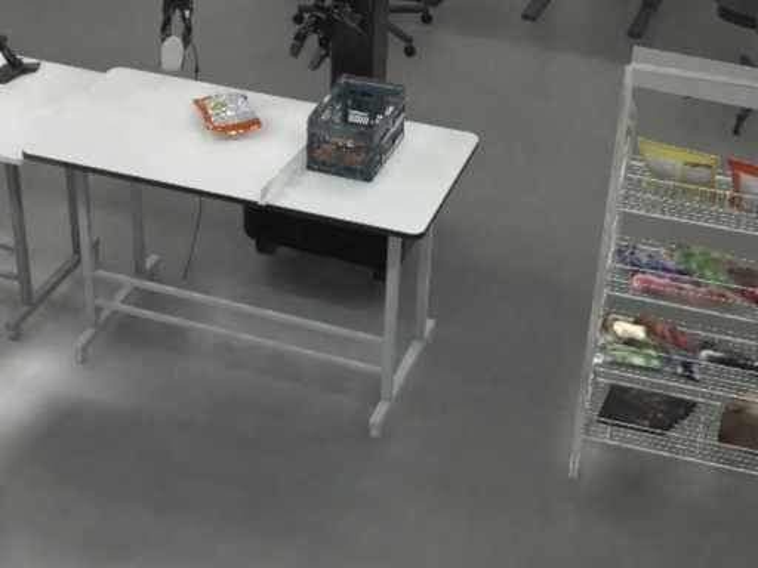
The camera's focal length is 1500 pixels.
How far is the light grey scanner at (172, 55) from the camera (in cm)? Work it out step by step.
Real span ≈ 9.8 cm
Opposite edges: (172, 37), (172, 70)
Span in pixels = 70 - 37 = 33 px
Distance from the camera = focal length * real span / span in pixels = 1500 * 9.8 / 33 = 445.5 cm
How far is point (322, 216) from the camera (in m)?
4.044
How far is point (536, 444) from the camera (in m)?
4.433
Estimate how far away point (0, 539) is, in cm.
403.6
